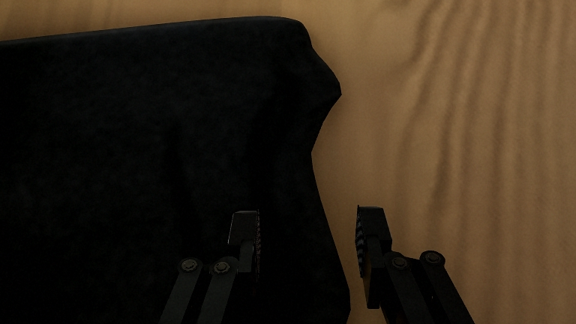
(1) Any idea how far pixel (160, 154) is from pixel (296, 251), in centimeters? Round it.
Solution: They're about 7 centimeters apart.
(2) Along the viewing direction, how far away is pixel (133, 224), in centimeters? Round it.
Solution: That's 20 centimeters.
(3) How far does the camera sit from pixel (137, 158), in centimeters? Round it.
Solution: Looks like 21 centimeters.
(4) Distance of pixel (298, 55) from the lens, in centimeters? Round it.
Solution: About 22 centimeters.
(5) Does pixel (160, 154) sit beyond the 10 centimeters mark from the camera?
Solution: Yep
(6) does pixel (296, 251) exceed 29 centimeters in distance from the camera
Solution: Nope
(7) how far is pixel (132, 117) from pixel (137, 158) in real life
(in centimeters) Round it.
Solution: Best guess: 2 centimeters.
